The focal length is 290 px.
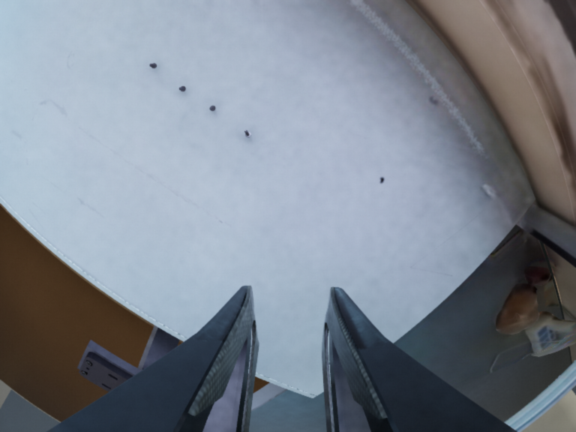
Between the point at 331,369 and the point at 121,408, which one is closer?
the point at 121,408

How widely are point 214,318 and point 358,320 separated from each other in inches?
1.49

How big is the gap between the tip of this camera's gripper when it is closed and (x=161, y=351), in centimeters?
39.1

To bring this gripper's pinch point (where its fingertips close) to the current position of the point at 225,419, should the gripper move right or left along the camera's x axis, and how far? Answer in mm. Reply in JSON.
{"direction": "left", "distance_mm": 19}

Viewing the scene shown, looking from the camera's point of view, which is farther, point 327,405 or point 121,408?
point 327,405

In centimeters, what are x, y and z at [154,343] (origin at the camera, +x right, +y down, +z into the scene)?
(-20.9, 19.8, 38.4)

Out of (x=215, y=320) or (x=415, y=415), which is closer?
(x=415, y=415)

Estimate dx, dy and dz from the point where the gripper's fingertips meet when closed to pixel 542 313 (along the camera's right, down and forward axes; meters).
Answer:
(0.498, 0.160, 0.285)

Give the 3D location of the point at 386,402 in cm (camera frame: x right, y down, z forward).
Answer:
(1.6, 3.1, 3.8)

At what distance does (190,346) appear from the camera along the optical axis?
0.055 meters

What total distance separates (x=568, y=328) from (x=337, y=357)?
0.727m

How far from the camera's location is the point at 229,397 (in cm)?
7.3

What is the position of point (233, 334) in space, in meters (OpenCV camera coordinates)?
(-0.013, 0.028, 0.062)

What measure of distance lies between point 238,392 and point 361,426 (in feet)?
0.125

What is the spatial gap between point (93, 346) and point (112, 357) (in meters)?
0.029

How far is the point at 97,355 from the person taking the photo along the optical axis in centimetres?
28.4

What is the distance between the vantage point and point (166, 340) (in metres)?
0.405

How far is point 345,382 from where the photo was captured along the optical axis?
76mm

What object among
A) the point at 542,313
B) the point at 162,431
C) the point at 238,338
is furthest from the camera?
the point at 542,313

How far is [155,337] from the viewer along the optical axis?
1.296 ft

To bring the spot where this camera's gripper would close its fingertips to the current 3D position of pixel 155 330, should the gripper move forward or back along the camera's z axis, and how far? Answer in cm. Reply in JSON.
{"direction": "forward", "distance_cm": 32.2}

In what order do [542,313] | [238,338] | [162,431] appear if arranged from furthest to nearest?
1. [542,313]
2. [238,338]
3. [162,431]

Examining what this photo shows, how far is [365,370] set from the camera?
48 mm

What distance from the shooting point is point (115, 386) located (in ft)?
0.980

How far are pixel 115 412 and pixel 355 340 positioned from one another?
5.1 cm

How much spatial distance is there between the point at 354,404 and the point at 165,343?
16.52 inches

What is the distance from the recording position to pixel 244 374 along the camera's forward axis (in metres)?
0.080
